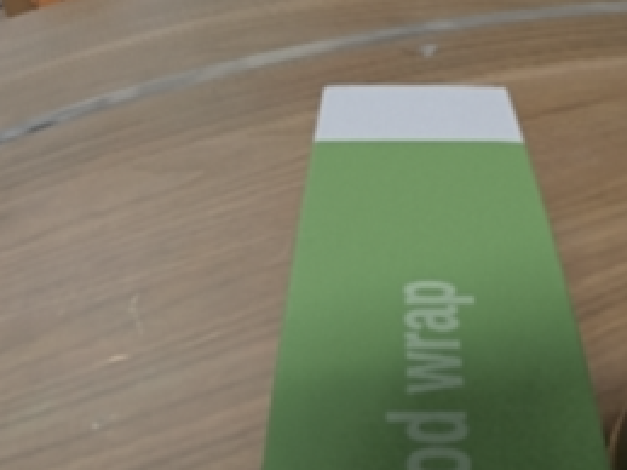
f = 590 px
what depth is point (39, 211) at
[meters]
0.25 meters

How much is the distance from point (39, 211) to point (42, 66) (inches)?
7 inches

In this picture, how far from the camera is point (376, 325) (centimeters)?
11 centimeters

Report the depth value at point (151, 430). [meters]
0.16 meters

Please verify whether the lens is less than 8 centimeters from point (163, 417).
No

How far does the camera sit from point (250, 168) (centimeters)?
26 centimeters

